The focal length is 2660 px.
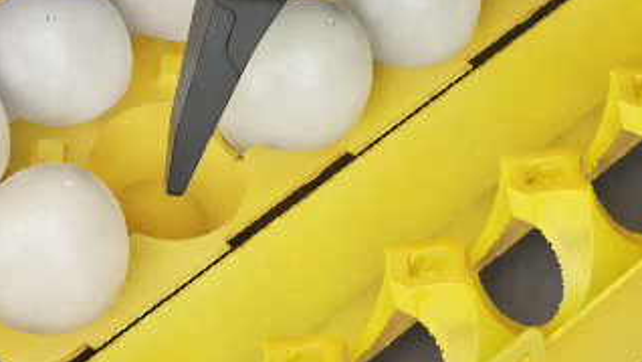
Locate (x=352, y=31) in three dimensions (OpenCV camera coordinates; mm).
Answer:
(8, -39, 687)

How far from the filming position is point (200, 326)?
67.4 cm

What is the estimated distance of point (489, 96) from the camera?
0.725m

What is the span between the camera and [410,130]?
708 millimetres

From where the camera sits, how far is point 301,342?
2.111 feet

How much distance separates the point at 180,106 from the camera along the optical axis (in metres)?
0.621

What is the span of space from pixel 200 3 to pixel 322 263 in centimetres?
9.8

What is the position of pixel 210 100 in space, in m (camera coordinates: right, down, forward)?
(-0.025, -0.019, 0.615)

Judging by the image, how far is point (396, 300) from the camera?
65.9cm

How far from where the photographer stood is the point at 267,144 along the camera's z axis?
69.6 cm

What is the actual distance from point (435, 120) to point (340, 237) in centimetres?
4.3

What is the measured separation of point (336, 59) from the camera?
68.2cm

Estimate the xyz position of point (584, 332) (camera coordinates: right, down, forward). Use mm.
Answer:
(63, 36, 634)

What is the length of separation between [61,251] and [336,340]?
70 mm

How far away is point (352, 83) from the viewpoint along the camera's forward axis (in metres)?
0.688
